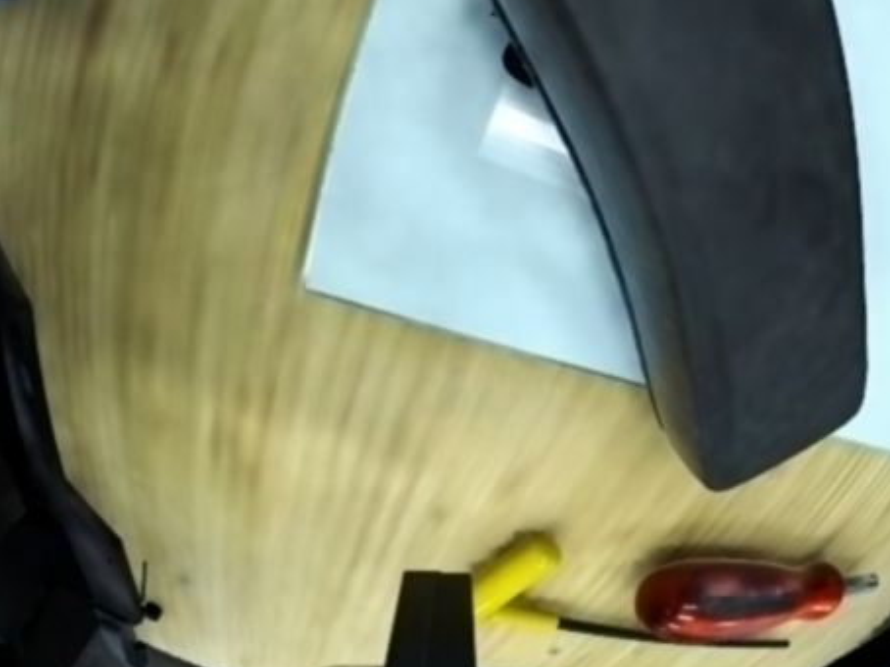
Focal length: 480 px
Question: Gripper needs to face the spot at (x=12, y=193). What's the shift across and up/down in cm?
Answer: 13.3 centimetres to the left, 9.3 centimetres up

Question: sideways + vertical offset from gripper axis to the spot at (x=371, y=305)
Measure in cm.
Answer: 1.6 centimetres to the left, 5.9 centimetres up

Question: Estimate the left/right move needed to align the gripper with the yellow hex key at (x=514, y=571). Measure in cm.
Answer: 2.1 centimetres to the right

Question: How much do I need to move up or down, in my own frame, to center the gripper on the spot at (x=642, y=291) in cm?
Answer: 6.1 centimetres up

Question: You're trying to reach the red screwdriver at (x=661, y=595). Move left or right?
Answer: right

Question: Determine if the end effector, advanced 10 centimetres along its pointing direction, would still be short of the yellow hex key at (x=514, y=571). Return a boolean.
Answer: false

Question: What lateral offset separates the spot at (x=642, y=291) from the gripper's fingertips in cm?
Answer: 3.9 centimetres to the right

